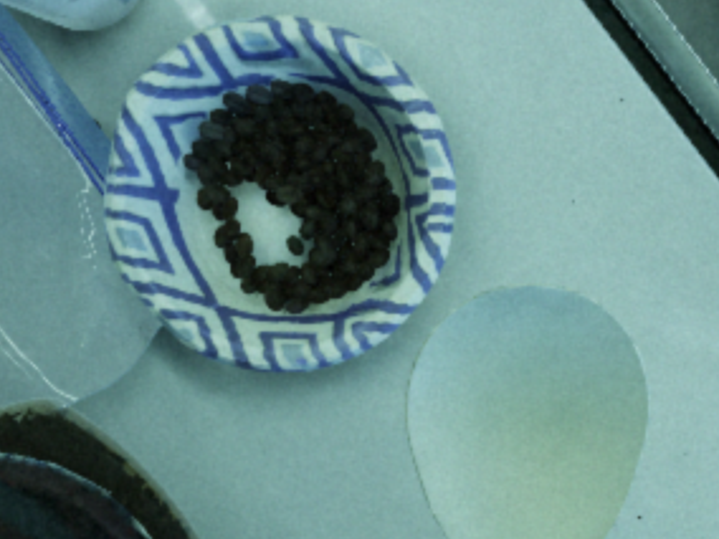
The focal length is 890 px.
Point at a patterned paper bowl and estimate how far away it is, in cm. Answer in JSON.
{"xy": [175, 282], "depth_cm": 39.5}
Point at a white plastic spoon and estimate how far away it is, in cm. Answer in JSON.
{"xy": [520, 423], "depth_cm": 14.2}
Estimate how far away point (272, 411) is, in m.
0.42
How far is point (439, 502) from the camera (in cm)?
14.0
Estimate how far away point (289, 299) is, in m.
0.41
